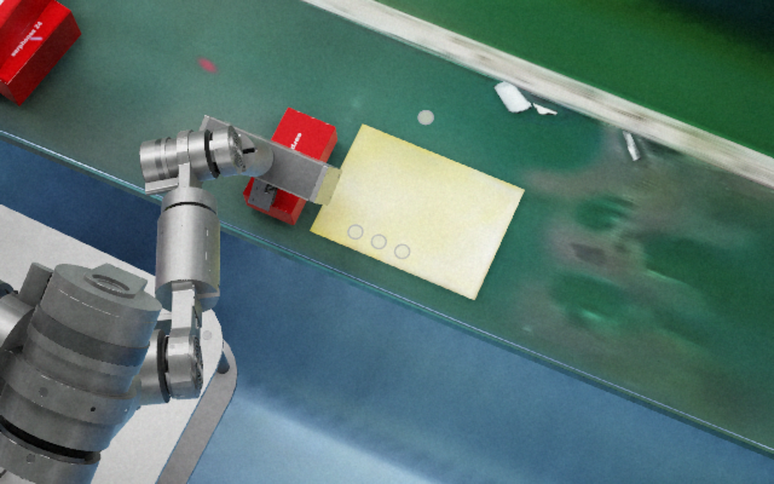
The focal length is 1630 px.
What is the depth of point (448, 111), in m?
2.007
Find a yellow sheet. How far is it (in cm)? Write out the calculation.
Position in the image: (449, 231)
Edges: (393, 266), (440, 156)
Size in pixels = √((440 - 393)² + (266 - 156)²) = 120 px
True size ≈ 15.0 cm
Distance = focal length × true size / size in pixels = 1630 × 15.0 / 120 = 203.8 cm
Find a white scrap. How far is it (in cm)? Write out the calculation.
Position in the image: (510, 94)
Edges: (503, 81), (522, 112)
Size in pixels = √((522 - 503)² + (112 - 81)²) = 36 px
True size ≈ 4.7 cm
Distance = focal length × true size / size in pixels = 1630 × 4.7 / 36 = 212.8 cm
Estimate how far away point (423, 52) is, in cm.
203.5
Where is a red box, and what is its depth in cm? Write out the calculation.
Position in the image: (22, 65)
Edges: (6, 97), (70, 10)
Size in pixels = √((70 - 6)² + (97 - 10)²) = 108 px
True size ≈ 13.4 cm
Distance = focal length × true size / size in pixels = 1630 × 13.4 / 108 = 202.2 cm
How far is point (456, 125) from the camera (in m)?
2.001
